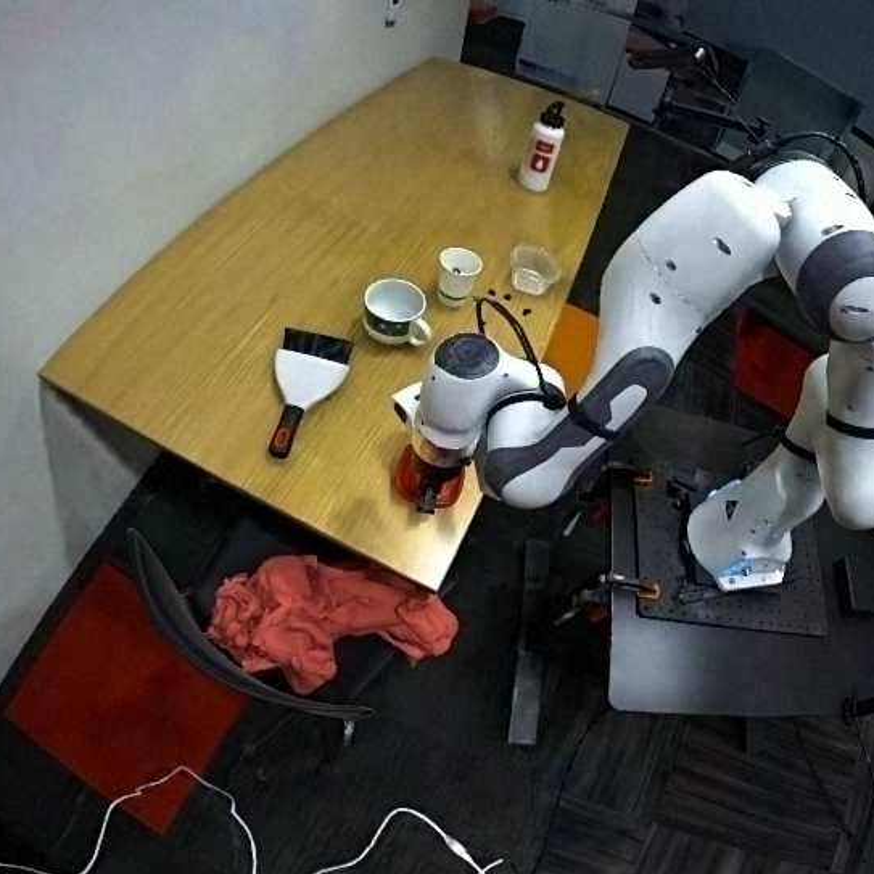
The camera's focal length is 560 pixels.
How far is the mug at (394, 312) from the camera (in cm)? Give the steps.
Physical size ≈ 11.2 cm
Edge pixels: (364, 312), (422, 312)
Size in the image = 422 - 364 = 58 px
Distance = focal length × physical size / size in the image = 560 × 11.2 / 58 = 108.1 cm
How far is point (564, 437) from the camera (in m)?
0.523
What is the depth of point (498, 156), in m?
1.552
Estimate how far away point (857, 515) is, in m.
0.478
